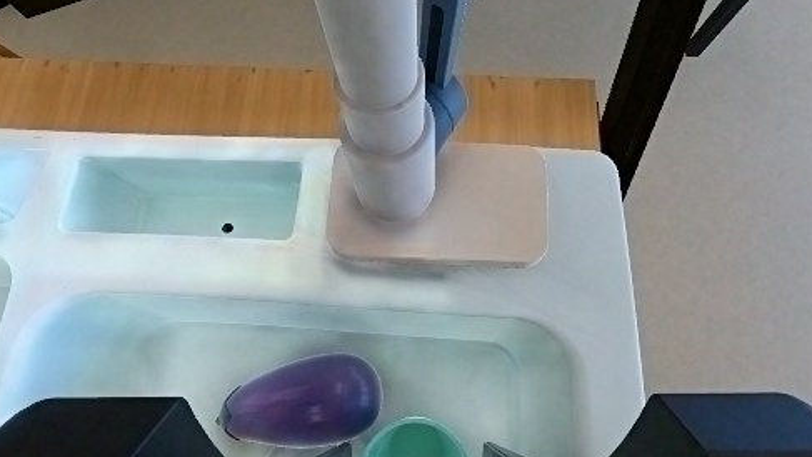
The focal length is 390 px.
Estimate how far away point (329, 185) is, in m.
0.16
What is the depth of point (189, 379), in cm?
19.8
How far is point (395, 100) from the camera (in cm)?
9.1
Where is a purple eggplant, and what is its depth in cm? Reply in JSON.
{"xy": [340, 389], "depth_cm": 15.9}
